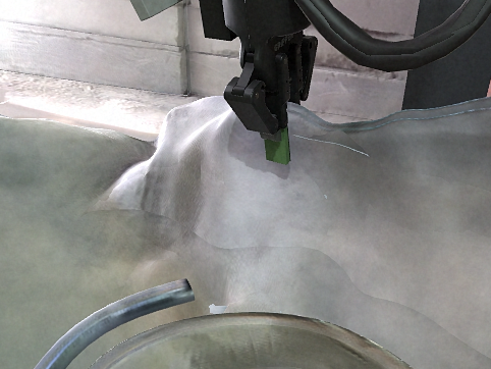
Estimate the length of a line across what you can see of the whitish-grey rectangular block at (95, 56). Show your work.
Actual span ~ 12.0 cm
Edges: (92, 83), (98, 33)
Span in the image = sqrt((98 - 92)**2 + (83 - 33)**2) = 50 px
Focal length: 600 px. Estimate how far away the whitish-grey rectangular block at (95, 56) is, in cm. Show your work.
Depth = focal length * actual span / span in the image = 600 * 12.0 / 50 = 144.0 cm
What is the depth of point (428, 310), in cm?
53.3
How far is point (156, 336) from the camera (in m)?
0.444
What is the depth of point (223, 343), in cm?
45.9
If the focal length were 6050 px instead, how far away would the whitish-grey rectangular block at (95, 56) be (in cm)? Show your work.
Depth = focal length * actual span / span in the image = 6050 * 12.0 / 50 = 1452.0 cm
